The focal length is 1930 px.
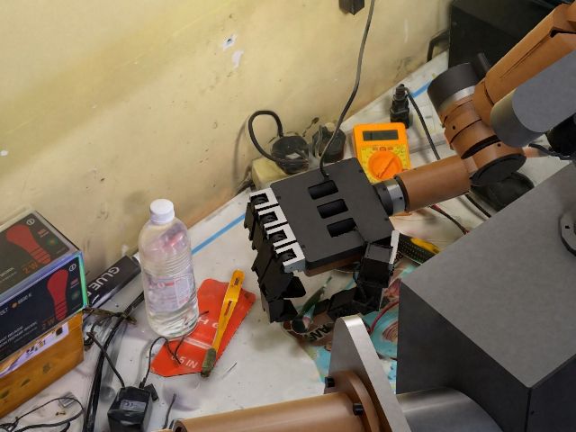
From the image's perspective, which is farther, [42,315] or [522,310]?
[42,315]

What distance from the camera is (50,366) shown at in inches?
93.57

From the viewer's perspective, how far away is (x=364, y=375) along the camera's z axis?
63.76 inches

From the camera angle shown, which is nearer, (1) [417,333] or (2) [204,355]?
(1) [417,333]

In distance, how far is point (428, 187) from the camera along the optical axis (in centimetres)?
236.3

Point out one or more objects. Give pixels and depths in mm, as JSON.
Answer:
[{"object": "orange-brown package", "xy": [35, 346], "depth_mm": 2325}, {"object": "black product box", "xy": [49, 306], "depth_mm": 2304}, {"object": "clear plastic water bottle", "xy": [172, 245], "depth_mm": 2347}, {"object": "orange cardboard box", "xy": [51, 360], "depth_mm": 2370}]

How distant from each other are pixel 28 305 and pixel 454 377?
758 millimetres

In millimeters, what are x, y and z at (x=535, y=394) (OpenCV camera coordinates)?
(203, 147, 1580)

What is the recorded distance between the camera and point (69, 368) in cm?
241.0

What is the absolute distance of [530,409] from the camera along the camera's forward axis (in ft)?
5.22

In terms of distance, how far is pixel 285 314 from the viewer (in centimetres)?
239.2

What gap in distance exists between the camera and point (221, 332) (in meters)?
2.44

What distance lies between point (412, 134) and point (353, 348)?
1032mm

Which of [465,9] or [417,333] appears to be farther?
[465,9]

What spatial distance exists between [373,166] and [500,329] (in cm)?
98.5

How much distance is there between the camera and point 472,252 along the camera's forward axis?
1.67 m

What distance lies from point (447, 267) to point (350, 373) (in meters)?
0.12

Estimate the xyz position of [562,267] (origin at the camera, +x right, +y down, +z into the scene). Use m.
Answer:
(0.237, 0.045, 1.658)
